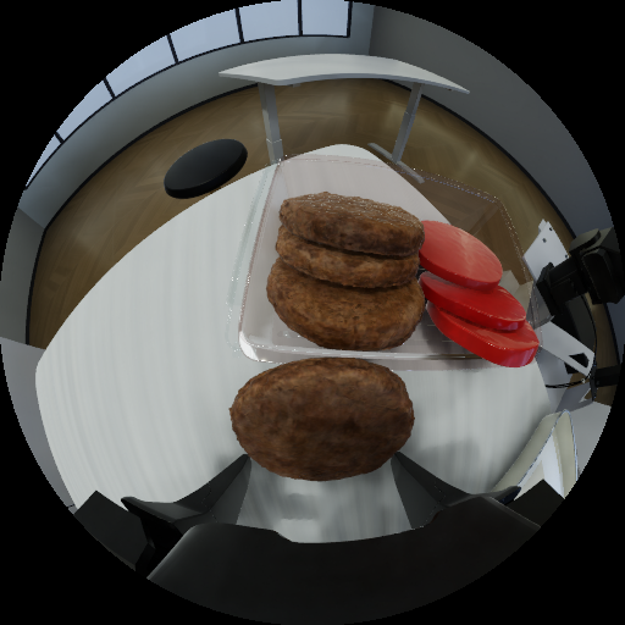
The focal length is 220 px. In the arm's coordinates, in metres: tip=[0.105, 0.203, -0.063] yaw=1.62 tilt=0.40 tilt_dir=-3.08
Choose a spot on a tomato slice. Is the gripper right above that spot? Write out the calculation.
Tomato slice: at (473, 271)
Going straight down, the gripper lands at: (321, 458)
Offset right in the image ≈ 0.101 m
Offset up in the image ≈ 0.114 m
Image right, in the arm's axes = (cos(yaw), sin(yaw)) = (cos(1.62), sin(1.62)) = (-0.049, 0.999)
Image up, in the arm's axes = (-sin(yaw), cos(yaw)) = (-0.999, -0.049)
Move = offset right × image right + offset up × image up = 0.101 × (-0.049, 0.999) + 0.114 × (-0.999, -0.049) = (-0.119, 0.095) m
Target = tip + move = (0.105, 0.203) + (-0.119, 0.095) = (-0.014, 0.298) m
Distance to move = √((-0.119)² + 0.095²) = 0.152 m
Lined up (within 0.02 m)? 0.152 ≥ 0.02, so no
